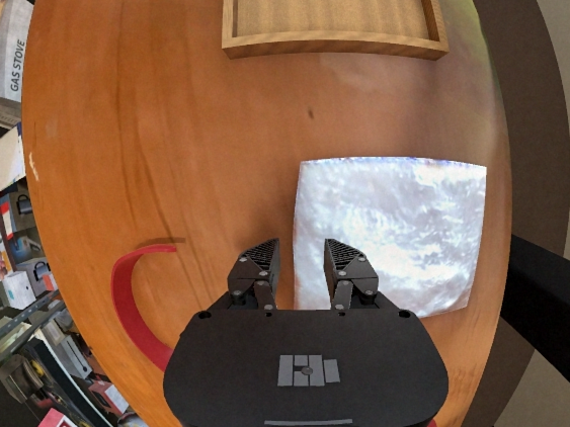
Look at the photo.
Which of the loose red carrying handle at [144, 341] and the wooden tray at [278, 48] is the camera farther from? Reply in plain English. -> Between the loose red carrying handle at [144, 341] and the wooden tray at [278, 48], the greater distance from the camera belongs to the loose red carrying handle.
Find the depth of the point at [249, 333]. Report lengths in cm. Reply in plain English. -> The range from the camera to the point at [249, 333] is 7.1 cm.
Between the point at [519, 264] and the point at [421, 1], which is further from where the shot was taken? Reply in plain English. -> For the point at [421, 1] versus the point at [519, 264], the deeper object is the point at [519, 264].
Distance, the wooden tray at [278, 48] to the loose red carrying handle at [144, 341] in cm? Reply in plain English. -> Straight-line distance, the wooden tray at [278, 48] to the loose red carrying handle at [144, 341]: 31.6 cm.
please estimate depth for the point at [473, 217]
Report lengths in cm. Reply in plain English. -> The point at [473, 217] lies at roughly 19.1 cm from the camera.
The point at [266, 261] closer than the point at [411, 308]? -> Yes.
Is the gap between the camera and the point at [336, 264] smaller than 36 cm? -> Yes.
